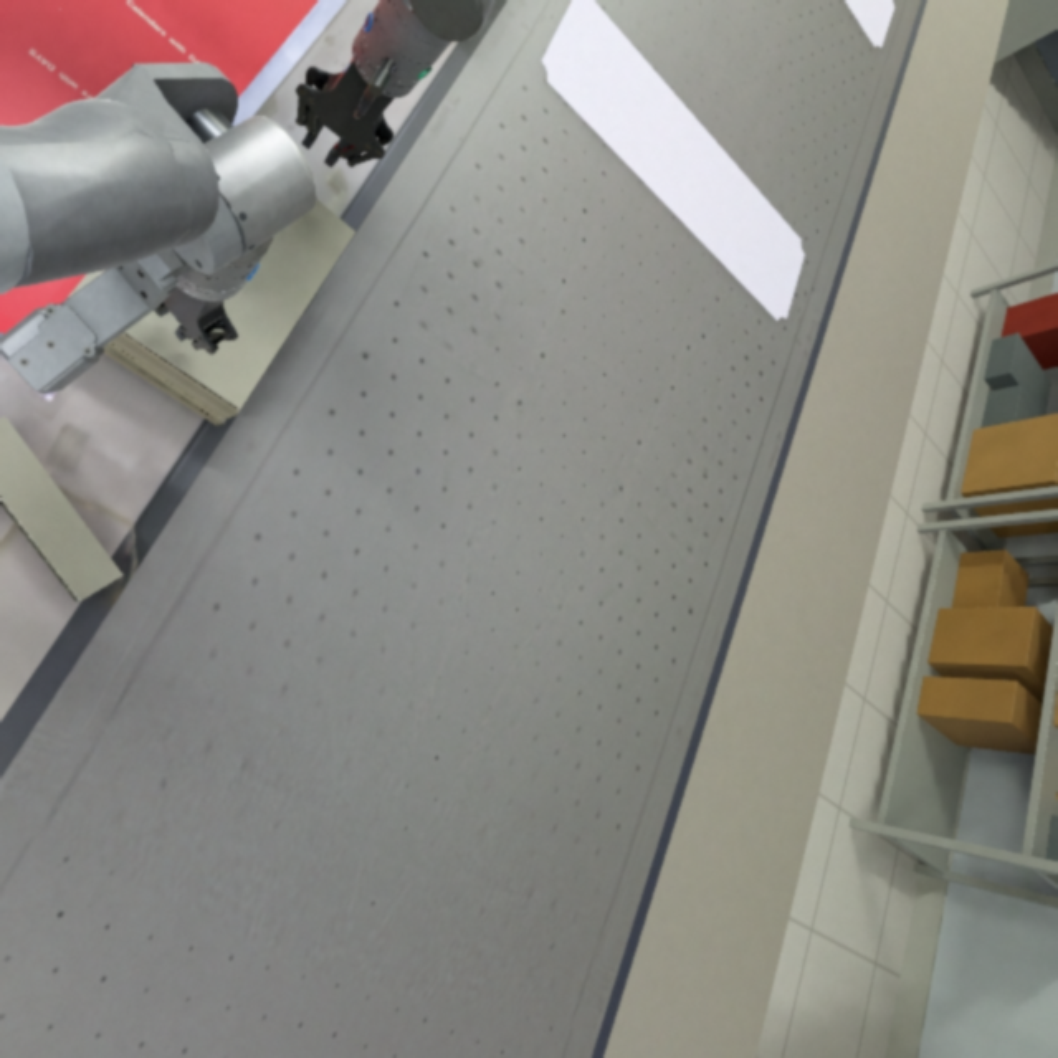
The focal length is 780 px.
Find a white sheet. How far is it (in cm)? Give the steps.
Pixel: (670, 161)
Edges: (558, 27), (792, 297)
Span in pixels = √((792 − 558)² + (297 − 27)²) = 357 px
True span ≈ 57.8 cm
Distance from the camera = focal length × true span / span in pixels = 780 × 57.8 / 357 = 126.3 cm
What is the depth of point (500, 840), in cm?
91.7
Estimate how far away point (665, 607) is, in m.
1.116
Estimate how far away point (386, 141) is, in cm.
73.8
